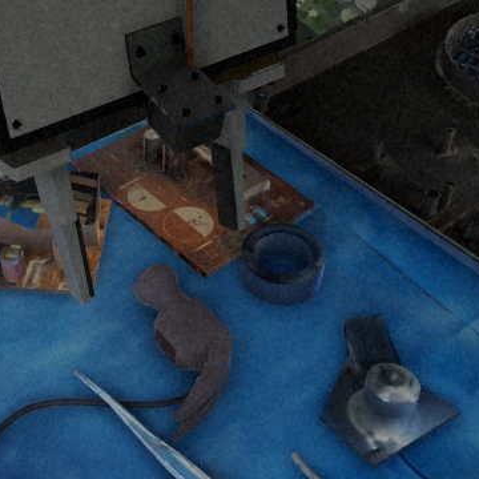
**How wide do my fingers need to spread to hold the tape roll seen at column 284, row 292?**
4.9 cm

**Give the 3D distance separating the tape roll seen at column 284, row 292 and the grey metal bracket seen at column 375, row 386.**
8.1 cm

